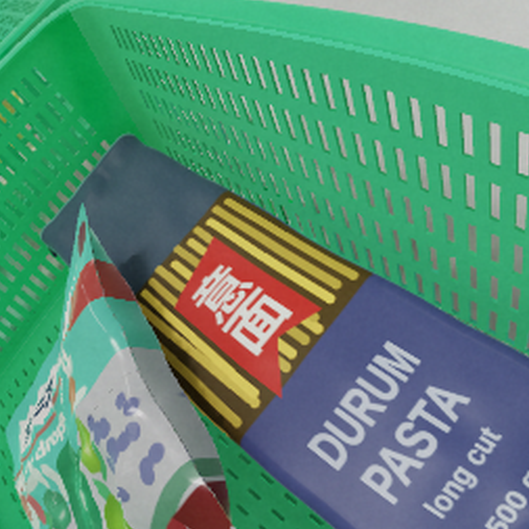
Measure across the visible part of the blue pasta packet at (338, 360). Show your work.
True size ≈ 6.7 cm
Edges: (274, 477), (384, 278)
Size in pixels = √((384 − 274)² + (477 − 278)²) = 227 px
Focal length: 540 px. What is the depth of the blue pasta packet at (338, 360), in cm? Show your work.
Depth = focal length × true size / size in pixels = 540 × 6.7 / 227 = 15.9 cm
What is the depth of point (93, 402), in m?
0.144
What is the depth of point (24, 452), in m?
0.187
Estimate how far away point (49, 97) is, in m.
0.238
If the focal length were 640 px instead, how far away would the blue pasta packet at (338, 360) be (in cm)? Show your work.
Depth = focal length × true size / size in pixels = 640 × 6.7 / 227 = 18.9 cm
